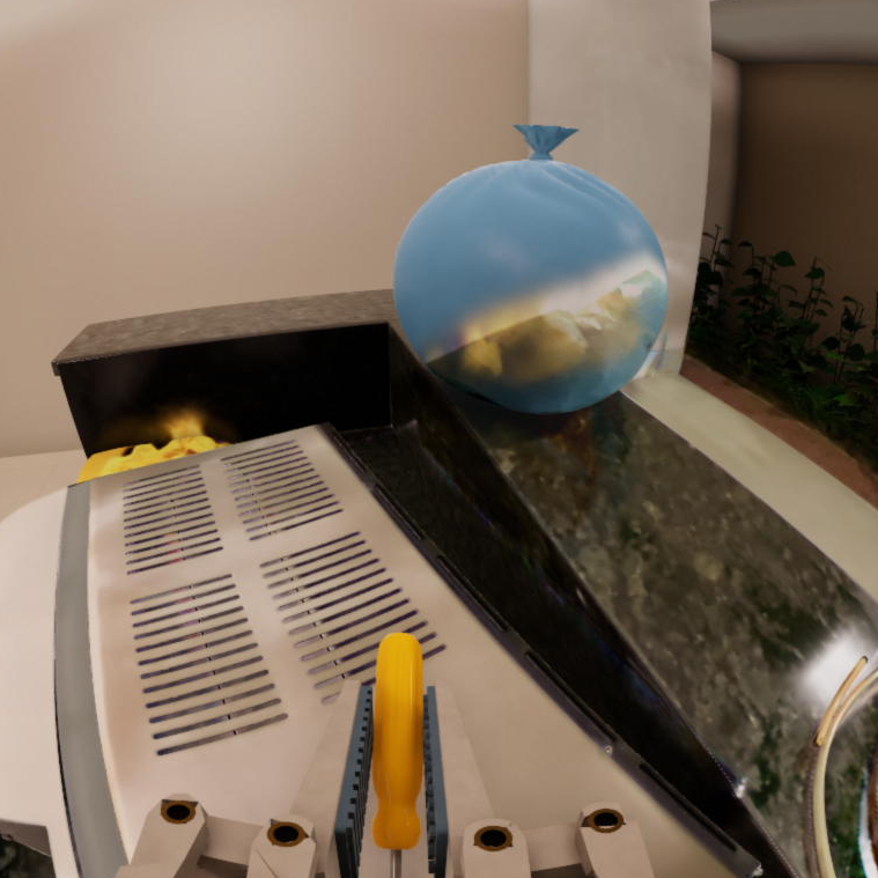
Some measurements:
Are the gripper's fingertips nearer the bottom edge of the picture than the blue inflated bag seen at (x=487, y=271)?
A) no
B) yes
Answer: B
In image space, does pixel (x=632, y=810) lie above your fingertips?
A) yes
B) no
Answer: B
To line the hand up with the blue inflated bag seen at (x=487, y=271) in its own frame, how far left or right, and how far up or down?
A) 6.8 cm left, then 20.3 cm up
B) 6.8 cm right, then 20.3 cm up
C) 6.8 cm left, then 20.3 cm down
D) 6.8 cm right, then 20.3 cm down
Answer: B
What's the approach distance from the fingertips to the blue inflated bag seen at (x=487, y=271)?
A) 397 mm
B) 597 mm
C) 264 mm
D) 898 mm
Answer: C
